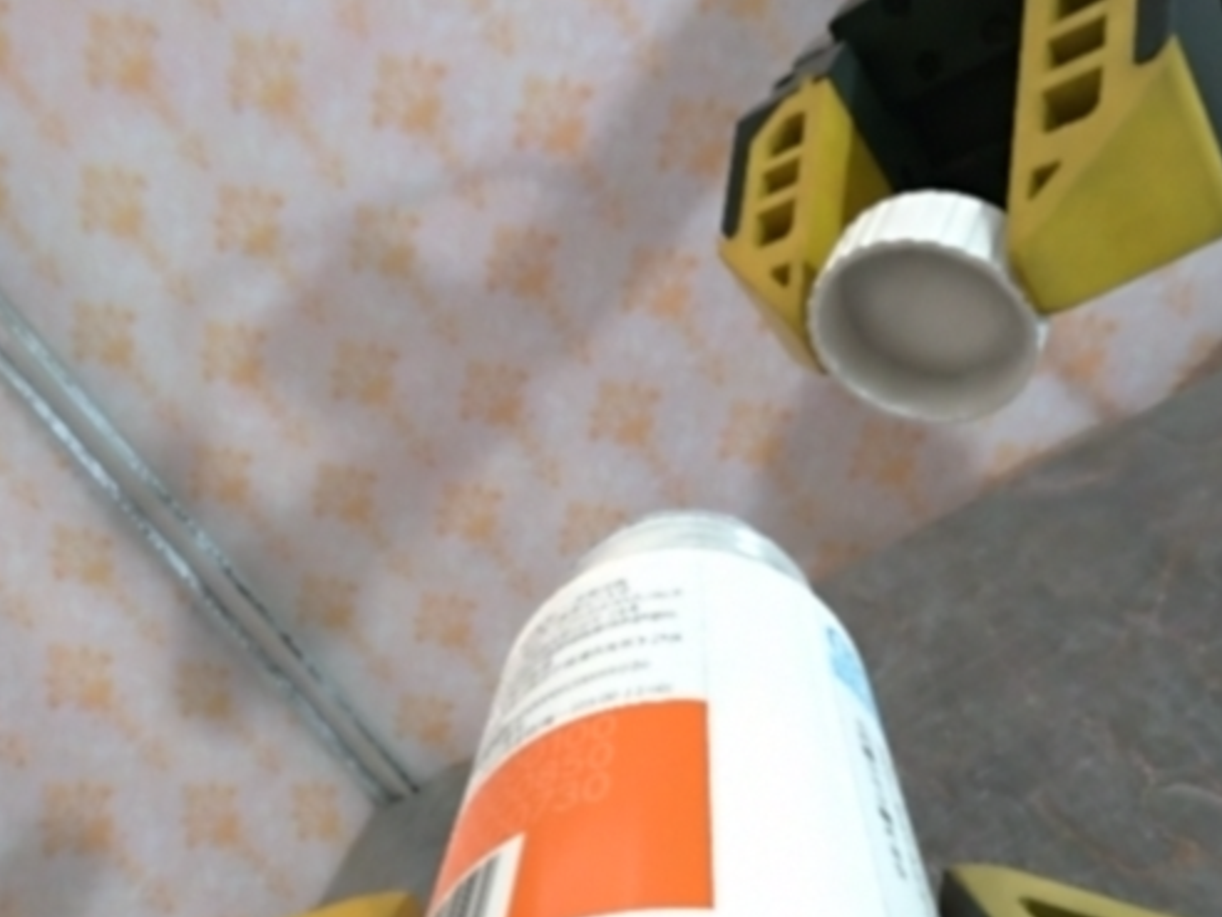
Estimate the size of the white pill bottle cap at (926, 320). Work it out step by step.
True size ≈ 4.4 cm
Endpoints: (877, 204), (969, 422)
Apparent size = √((969 − 877)² + (422 − 204)²) = 237 px
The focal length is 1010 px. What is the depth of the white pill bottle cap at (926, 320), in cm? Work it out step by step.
Depth = focal length × true size / apparent size = 1010 × 4.4 / 237 = 18.8 cm
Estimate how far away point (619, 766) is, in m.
0.08
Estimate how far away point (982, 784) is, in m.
0.42
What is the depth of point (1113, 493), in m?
0.56
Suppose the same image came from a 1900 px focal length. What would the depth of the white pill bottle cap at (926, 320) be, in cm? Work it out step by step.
Depth = focal length × true size / apparent size = 1900 × 4.4 / 237 = 35.3 cm
